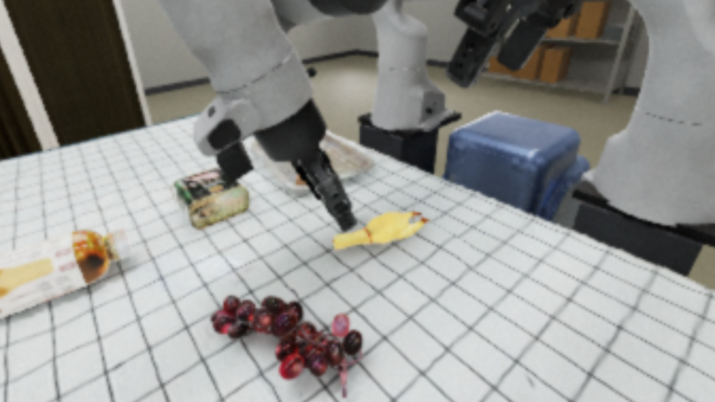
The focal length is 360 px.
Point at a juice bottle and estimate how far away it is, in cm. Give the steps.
Position in the image: (15, 279)
Endpoints: (12, 251), (30, 305)
Size in the image = √((30 - 12)² + (305 - 251)²) = 57 px
True size ≈ 6.5 cm
Depth = focal length × true size / size in the image = 360 × 6.5 / 57 = 41.1 cm
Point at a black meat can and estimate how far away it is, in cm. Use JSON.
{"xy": [205, 190], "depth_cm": 54.8}
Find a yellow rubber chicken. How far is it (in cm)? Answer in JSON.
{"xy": [398, 222], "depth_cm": 49.0}
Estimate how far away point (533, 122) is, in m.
0.801
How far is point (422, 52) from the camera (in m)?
0.793
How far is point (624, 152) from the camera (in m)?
0.526
